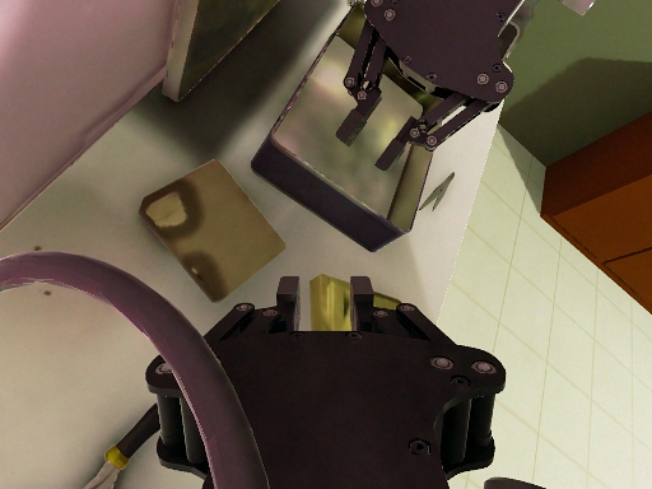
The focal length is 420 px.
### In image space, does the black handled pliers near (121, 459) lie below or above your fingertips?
below

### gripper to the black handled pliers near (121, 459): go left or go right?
left

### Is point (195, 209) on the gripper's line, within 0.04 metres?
no

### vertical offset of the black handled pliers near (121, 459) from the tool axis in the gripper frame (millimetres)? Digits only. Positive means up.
-106

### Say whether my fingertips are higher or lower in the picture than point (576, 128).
lower

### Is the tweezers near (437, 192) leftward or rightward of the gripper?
right

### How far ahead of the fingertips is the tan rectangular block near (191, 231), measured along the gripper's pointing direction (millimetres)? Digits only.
111

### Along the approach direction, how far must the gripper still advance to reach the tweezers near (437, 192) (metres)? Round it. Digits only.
0.29

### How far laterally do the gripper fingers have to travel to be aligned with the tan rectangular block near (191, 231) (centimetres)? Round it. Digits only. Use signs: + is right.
-9

